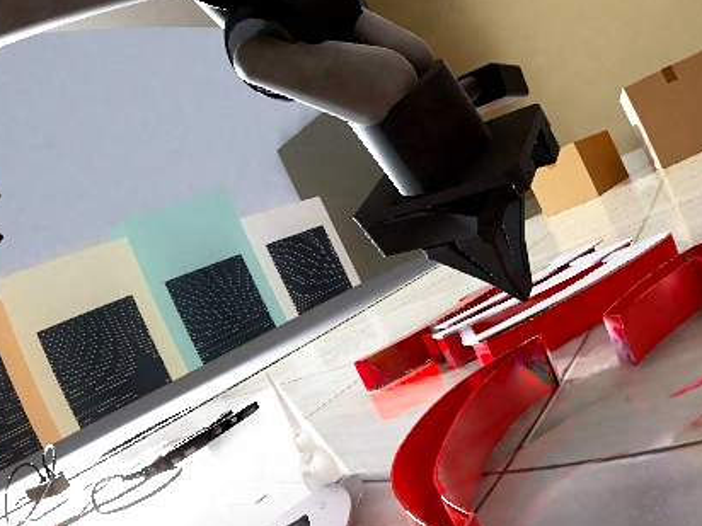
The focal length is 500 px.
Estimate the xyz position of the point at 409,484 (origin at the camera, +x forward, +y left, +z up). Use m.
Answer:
(0.274, -0.035, -0.131)

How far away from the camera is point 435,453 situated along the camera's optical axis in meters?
0.32

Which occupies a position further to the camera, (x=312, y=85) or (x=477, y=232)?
(x=477, y=232)

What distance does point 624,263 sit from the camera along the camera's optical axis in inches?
17.87

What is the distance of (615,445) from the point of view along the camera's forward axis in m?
0.24

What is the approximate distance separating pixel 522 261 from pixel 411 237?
7.4 cm

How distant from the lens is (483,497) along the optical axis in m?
0.26

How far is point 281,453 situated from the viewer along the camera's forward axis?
54.5 cm

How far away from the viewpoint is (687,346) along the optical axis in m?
0.30

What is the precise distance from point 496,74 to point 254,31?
145 millimetres

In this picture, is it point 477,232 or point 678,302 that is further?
point 678,302

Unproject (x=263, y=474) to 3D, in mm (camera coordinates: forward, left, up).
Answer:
(498, 95, -227)

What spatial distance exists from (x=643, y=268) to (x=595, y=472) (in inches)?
12.06

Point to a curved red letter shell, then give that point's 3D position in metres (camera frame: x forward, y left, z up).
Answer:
(493, 394), at (0.334, -0.101, -0.092)

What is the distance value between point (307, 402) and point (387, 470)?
1.352 feet

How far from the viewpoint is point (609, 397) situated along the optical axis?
0.982 feet

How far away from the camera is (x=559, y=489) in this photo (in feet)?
0.76
